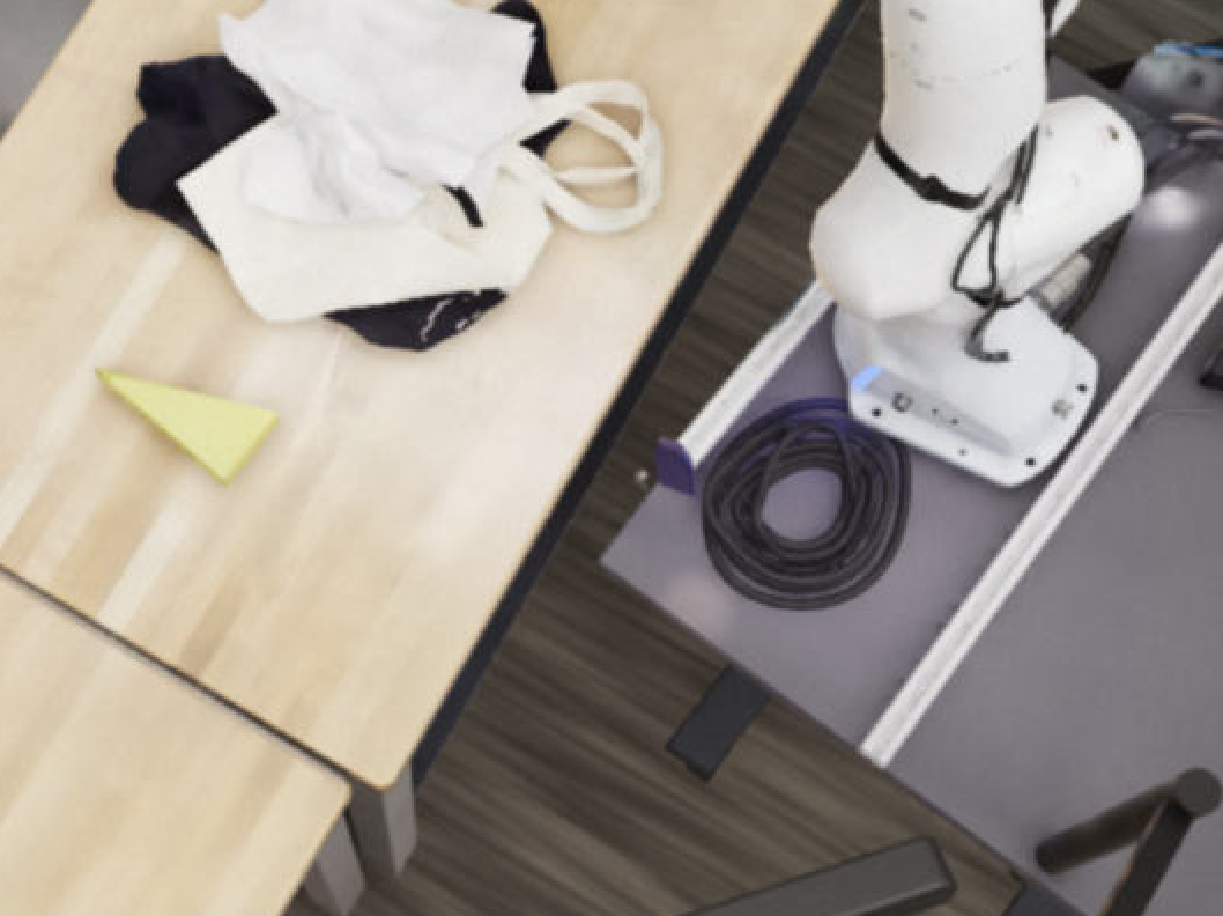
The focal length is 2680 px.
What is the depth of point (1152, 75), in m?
2.466
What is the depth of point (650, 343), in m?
3.034
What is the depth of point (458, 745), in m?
3.235
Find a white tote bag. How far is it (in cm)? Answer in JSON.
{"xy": [273, 269], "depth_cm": 235.9}
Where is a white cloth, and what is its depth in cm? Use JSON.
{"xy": [433, 123], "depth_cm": 232.3}
